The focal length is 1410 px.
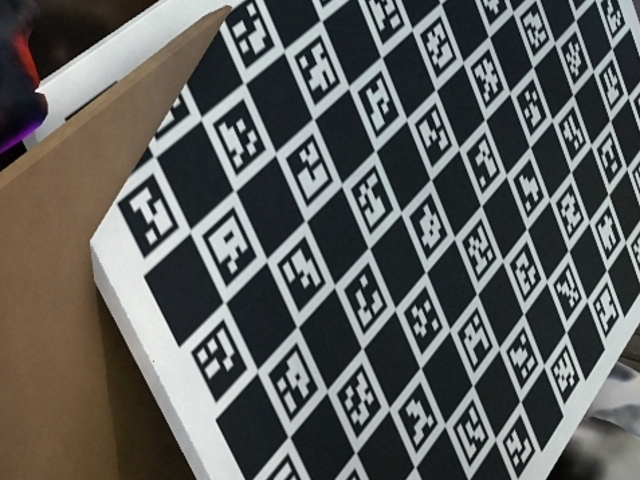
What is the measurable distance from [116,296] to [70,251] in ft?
0.06

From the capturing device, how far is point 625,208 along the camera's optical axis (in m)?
0.52

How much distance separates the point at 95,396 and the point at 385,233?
10.6 cm

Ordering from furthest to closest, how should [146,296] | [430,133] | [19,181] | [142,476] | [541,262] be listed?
[541,262] → [430,133] → [142,476] → [146,296] → [19,181]

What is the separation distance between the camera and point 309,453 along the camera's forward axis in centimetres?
35.8

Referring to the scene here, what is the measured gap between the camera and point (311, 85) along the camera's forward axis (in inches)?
14.79

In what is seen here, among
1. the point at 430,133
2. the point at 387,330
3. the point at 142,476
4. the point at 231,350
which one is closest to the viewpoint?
the point at 231,350

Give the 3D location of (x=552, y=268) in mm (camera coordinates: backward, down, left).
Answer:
(-470, 10, -77)

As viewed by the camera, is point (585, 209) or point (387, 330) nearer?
point (387, 330)

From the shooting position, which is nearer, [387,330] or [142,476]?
[142,476]

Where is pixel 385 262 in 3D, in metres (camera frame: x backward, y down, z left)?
(-0.394, 0.006, -0.018)

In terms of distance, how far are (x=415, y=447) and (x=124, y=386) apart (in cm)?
9.6

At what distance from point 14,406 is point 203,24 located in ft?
0.35

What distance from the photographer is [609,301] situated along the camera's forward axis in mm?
501

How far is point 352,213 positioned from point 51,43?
0.333ft

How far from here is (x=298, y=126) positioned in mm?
369

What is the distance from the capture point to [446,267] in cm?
41.9

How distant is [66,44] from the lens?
40.4 centimetres

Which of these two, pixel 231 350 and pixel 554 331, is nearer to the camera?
pixel 231 350

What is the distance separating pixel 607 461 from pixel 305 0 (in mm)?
206

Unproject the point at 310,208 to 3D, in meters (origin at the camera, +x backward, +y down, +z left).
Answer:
(-0.370, -0.008, 0.002)

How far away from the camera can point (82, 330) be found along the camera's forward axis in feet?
1.02

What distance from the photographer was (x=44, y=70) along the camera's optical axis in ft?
1.34
